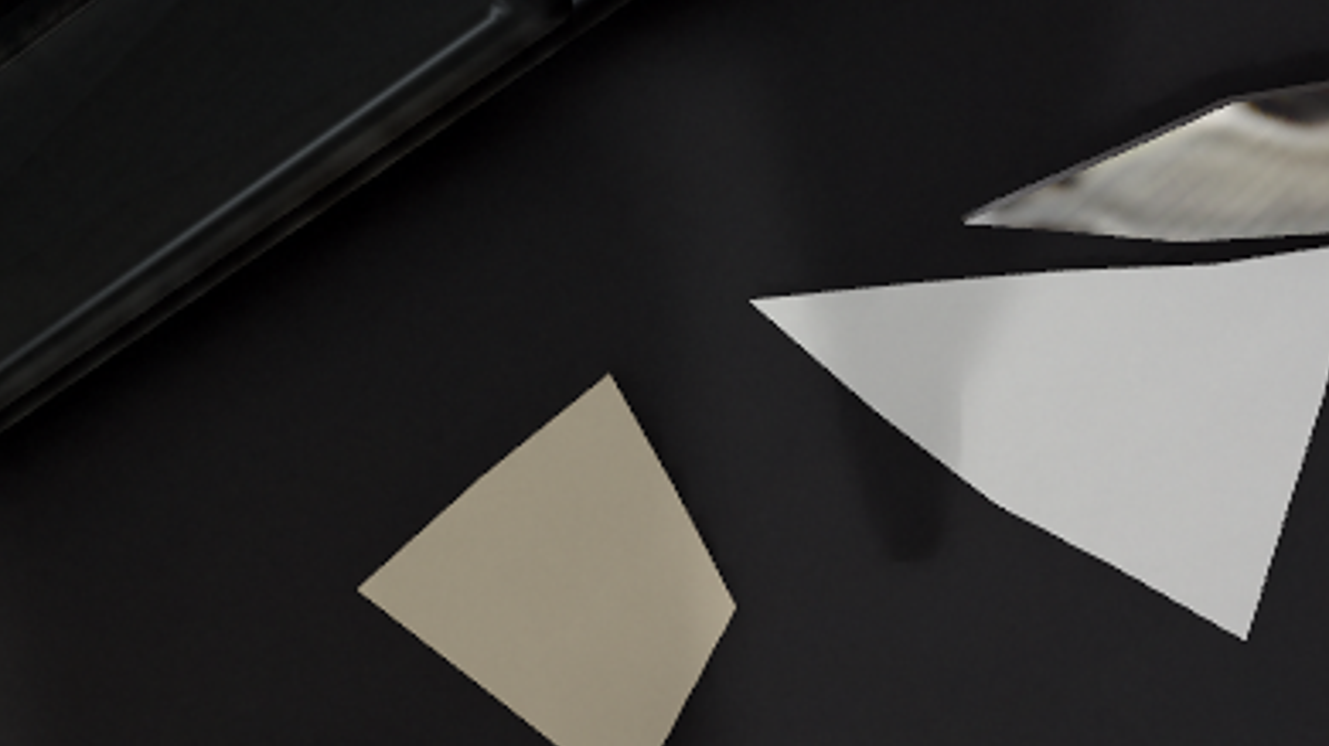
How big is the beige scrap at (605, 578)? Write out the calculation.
Actual size ~ 2.0 cm
Opposite edges: (480, 480), (708, 659)
Apparent size = sqrt((708 - 480)**2 + (659 - 480)**2) = 290 px
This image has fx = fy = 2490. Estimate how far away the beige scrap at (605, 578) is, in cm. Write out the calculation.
Distance = focal length * actual size / apparent size = 2490 * 2.0 / 290 = 17.2 cm
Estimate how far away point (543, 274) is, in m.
0.156
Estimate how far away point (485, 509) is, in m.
0.162
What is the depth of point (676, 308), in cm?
15.8
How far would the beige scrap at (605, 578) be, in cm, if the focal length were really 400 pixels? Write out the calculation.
Distance = focal length * actual size / apparent size = 400 * 2.0 / 290 = 2.8 cm
